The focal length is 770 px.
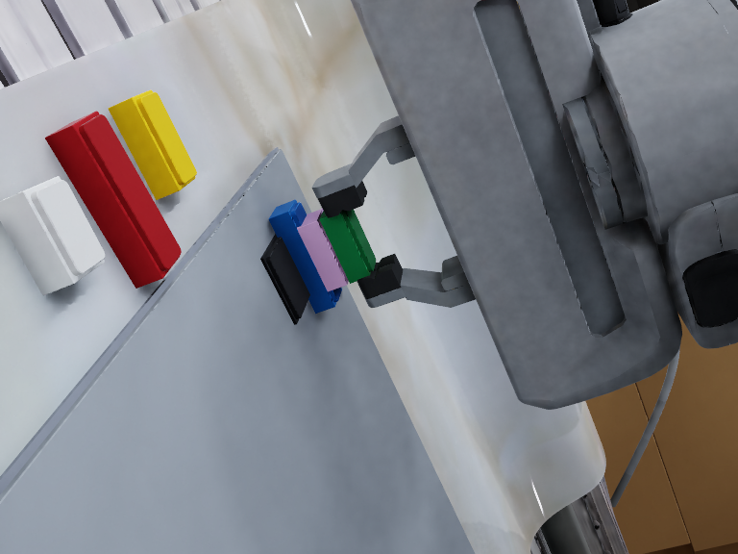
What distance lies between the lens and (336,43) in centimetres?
50.9

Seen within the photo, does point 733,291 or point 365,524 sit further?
point 365,524

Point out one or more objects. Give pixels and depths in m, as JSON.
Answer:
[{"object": "small white block", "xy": [50, 222], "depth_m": 0.178}, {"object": "yellow toy brick", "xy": [161, 158], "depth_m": 0.245}, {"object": "black rectangular block", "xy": [280, 259], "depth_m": 0.319}, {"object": "green toy block", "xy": [355, 256], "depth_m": 0.330}, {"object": "light pink building block", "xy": [326, 255], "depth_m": 0.331}, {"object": "red toy block", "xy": [82, 142], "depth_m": 0.205}]

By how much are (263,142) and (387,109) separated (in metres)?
0.192

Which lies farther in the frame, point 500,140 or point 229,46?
point 229,46

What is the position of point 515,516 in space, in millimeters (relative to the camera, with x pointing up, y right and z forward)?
(-203, 124, 653)

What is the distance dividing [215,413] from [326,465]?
80mm

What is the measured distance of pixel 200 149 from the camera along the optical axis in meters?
0.296

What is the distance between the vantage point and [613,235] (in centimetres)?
30.1

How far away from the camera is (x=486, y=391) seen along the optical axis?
0.628 m

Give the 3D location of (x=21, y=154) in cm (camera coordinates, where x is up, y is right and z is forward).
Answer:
(3.1, -8.7, 19.4)

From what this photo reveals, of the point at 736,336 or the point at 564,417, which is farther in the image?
the point at 564,417

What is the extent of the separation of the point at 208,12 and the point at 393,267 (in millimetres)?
146

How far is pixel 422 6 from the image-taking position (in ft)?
0.900

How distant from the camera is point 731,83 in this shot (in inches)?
9.95

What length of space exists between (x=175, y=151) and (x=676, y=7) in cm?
18.1

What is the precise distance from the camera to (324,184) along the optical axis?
316mm

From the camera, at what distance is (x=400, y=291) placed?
1.089 feet
